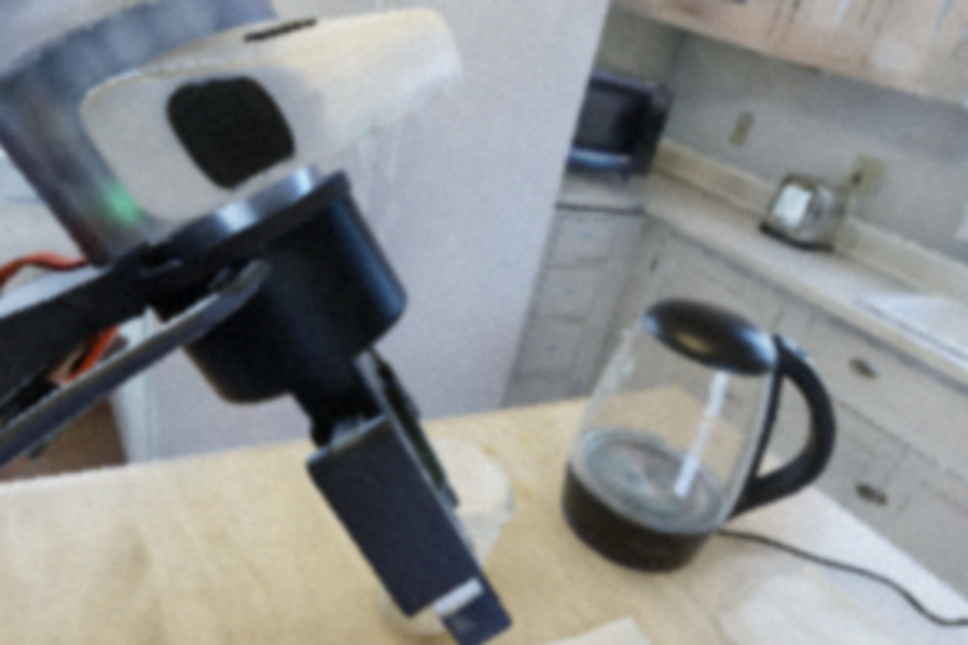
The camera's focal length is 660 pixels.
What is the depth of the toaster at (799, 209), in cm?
211.2
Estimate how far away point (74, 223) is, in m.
0.179
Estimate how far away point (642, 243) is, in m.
2.090
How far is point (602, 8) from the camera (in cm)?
147.6
